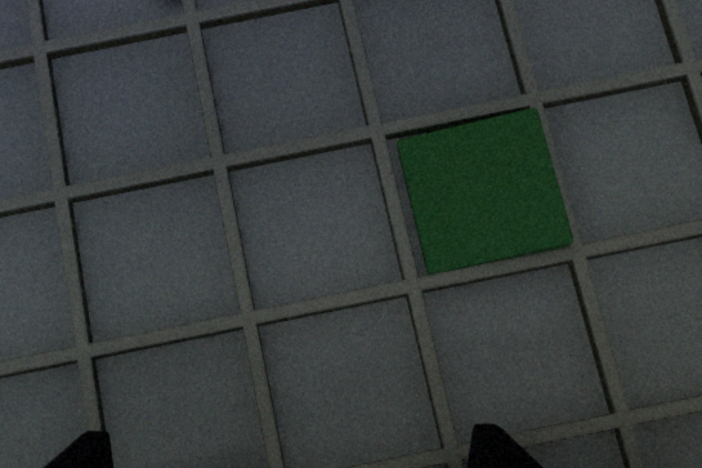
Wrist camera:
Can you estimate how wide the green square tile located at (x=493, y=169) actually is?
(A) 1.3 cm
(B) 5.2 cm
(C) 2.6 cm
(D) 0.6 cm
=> C
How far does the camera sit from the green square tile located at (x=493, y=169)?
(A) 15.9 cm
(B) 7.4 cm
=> A
